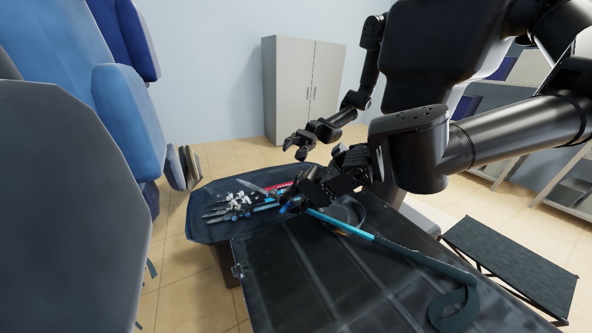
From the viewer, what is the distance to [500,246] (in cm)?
76.1

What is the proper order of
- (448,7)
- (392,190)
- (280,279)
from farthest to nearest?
(392,190) → (448,7) → (280,279)

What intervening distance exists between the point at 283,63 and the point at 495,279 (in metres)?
2.269

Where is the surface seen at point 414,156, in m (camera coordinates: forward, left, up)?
(0.242, -0.164, 0.014)

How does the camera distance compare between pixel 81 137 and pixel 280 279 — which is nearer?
pixel 81 137

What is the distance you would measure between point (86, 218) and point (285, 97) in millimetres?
2032

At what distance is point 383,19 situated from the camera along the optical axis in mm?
661

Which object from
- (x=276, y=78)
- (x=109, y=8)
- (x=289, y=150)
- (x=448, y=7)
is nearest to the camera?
(x=448, y=7)

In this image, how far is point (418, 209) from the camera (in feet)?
4.738

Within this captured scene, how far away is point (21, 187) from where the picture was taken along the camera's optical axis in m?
0.111

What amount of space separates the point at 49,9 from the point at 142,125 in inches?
7.06

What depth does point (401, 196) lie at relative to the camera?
32.92 inches

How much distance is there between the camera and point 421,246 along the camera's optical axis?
0.520 m

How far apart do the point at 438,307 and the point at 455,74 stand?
0.598m

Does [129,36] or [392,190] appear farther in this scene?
[392,190]

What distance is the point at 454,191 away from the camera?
5.538ft

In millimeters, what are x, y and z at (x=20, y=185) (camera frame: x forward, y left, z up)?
(111, 168, -11)

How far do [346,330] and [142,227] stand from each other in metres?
0.406

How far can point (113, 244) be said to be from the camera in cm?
18.4

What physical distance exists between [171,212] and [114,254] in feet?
4.343

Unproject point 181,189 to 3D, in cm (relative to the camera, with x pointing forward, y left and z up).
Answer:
(88.4, 56.4, -11.2)

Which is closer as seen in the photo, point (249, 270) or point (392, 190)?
point (249, 270)

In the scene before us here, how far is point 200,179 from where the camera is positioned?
158.3 centimetres
